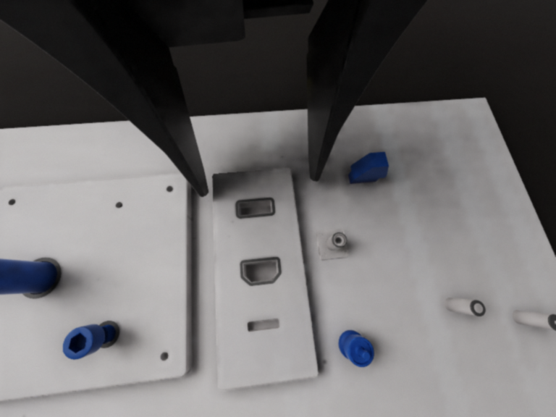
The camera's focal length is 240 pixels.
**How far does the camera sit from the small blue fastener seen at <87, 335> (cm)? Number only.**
10.2

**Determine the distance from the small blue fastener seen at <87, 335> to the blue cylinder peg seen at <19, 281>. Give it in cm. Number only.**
4.3

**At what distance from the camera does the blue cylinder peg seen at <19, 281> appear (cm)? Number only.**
10.9

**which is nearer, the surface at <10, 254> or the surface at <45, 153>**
surface at <10, 254>

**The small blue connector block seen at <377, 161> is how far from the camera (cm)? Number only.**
13.4

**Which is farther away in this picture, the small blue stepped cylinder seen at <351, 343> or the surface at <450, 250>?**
surface at <450, 250>

